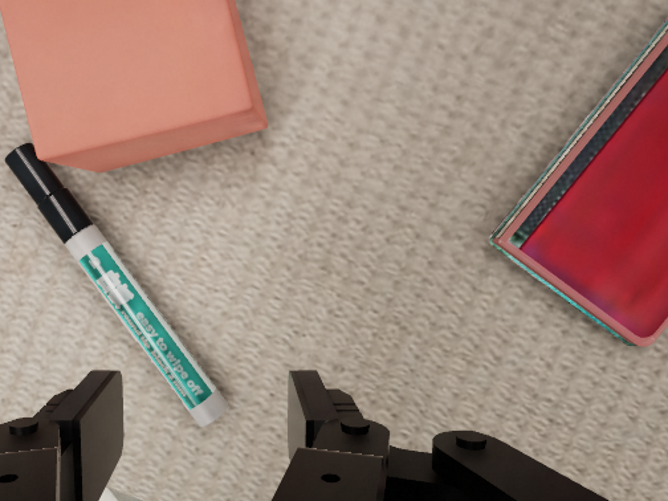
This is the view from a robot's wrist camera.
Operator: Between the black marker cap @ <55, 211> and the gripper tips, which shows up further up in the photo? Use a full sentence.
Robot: In the photo, the black marker cap @ <55, 211> appears further up.
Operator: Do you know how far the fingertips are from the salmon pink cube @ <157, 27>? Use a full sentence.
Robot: Measured at the fingertips, my distance to the salmon pink cube @ <157, 27> is 0.129 m.
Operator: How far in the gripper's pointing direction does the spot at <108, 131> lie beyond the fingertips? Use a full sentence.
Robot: The along-axis distance from the fingertips to the spot at <108, 131> works out to 0.068 m.
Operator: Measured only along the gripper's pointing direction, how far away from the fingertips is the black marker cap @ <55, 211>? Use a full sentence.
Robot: The gripper's remaining advance to be level with the black marker cap @ <55, 211> is 0.123 m.
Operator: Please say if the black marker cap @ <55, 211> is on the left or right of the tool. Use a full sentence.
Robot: To reach the black marker cap @ <55, 211>, the hand has to go left.
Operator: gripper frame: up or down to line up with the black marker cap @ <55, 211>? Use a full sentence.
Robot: In the gripper's frame, pointing straight at the black marker cap @ <55, 211> requires the gripper to move up.
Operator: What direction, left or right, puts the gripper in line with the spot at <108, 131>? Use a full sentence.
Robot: Aligning the TCP with the spot at <108, 131> requires a shift to the left.
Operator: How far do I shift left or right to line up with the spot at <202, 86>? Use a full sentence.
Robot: Laterally, the spot at <202, 86> lies away from the gripper tips by 0.004 m left.
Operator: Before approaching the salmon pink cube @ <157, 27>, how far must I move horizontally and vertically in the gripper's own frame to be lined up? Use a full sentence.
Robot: The in-plane displacement from the gripper axis to the salmon pink cube @ <157, 27> amounts to 0.019 m left and 0.108 m up.
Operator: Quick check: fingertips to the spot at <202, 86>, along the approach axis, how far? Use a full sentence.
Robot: The forward offset of the spot at <202, 86> from the gripper's fingertips along the approach axis is 0.069 m.
